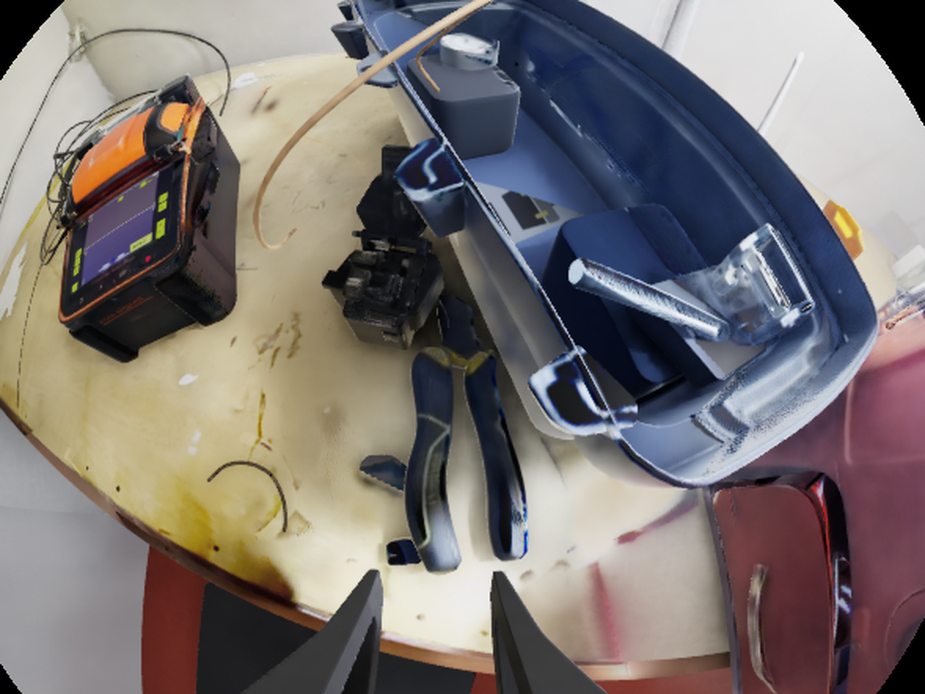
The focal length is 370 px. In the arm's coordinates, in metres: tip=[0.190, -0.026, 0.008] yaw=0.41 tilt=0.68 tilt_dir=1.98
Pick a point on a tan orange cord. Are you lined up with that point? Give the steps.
Tan orange cord: at (343, 93)
Where the gripper would land if it went straight down: (440, 549)
Error right in the picture ≈ -0.025 m
Error up in the picture ≈ 0.130 m
Picture right, in the arm's axes = (cos(yaw), sin(yaw)) = (cos(0.41), sin(0.41)) = (0.917, 0.399)
Picture up, in the arm's axes = (-sin(yaw), cos(yaw)) = (-0.399, 0.917)
Move = error right × picture right + error up × picture up = -0.025 × (0.917, 0.399) + 0.130 × (-0.399, 0.917) = (-0.075, 0.109) m
Goal = tip + move = (0.190, -0.026) + (-0.075, 0.109) = (0.115, 0.083) m
Distance to move = √((-0.075)² + 0.109²) = 0.132 m
Lined up (within 0.02 m)? 0.132 ≥ 0.02, so no
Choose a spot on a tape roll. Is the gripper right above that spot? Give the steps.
Tape roll: at (460, 54)
Where the gripper would land if it went straight down: (440, 549)
Error right in the picture ≈ 0.014 m
Error up in the picture ≈ 0.335 m
Picture right, in the arm's axes = (cos(yaw), sin(yaw)) = (cos(0.41), sin(0.41)) = (0.917, 0.399)
Picture up, in the arm's axes = (-sin(yaw), cos(yaw)) = (-0.399, 0.917)
Move = error right × picture right + error up × picture up = 0.014 × (0.917, 0.399) + 0.335 × (-0.399, 0.917) = (-0.121, 0.313) m
Goal = tip + move = (0.190, -0.026) + (-0.121, 0.313) = (0.069, 0.287) m
Distance to move = √((-0.121)² + 0.313²) = 0.336 m
Lined up (within 0.02 m)? 0.336 ≥ 0.02, so no
